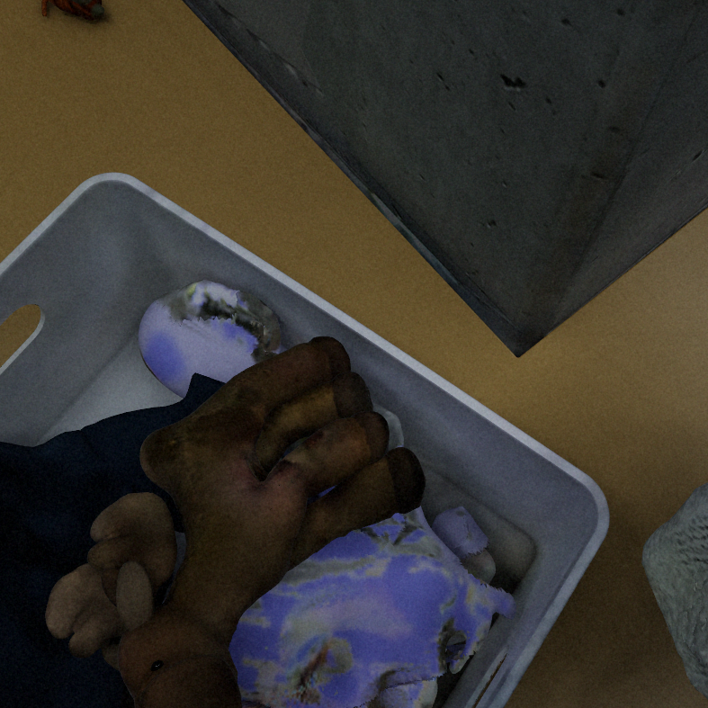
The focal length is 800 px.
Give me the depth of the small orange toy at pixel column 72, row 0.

760 mm.

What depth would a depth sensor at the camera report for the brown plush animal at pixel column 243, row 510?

The depth is 386 mm.

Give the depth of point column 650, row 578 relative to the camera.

It's roughly 373 mm from the lens.

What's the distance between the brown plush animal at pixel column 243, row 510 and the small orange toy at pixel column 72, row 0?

It comes to 590 mm.

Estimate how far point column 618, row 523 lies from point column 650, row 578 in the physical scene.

220 mm or so.

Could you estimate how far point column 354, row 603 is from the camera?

436 mm, roughly.

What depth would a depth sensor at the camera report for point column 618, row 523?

Around 586 mm.

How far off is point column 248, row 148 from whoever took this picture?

That's 720 mm.

